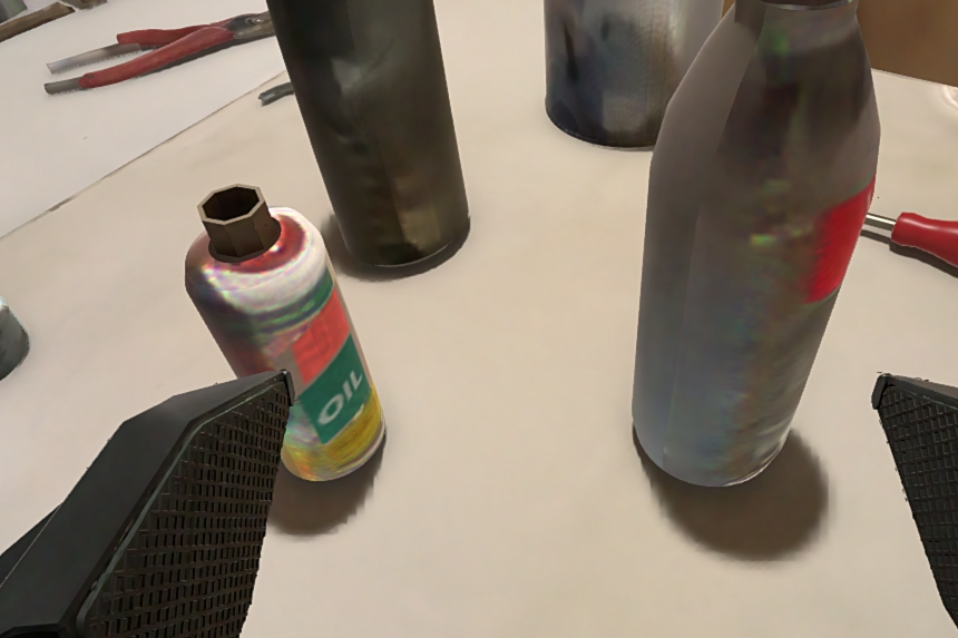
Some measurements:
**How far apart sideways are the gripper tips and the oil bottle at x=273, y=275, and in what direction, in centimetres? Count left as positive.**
8.2

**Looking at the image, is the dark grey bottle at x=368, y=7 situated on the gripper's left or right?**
left

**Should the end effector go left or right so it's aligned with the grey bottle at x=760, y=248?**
right

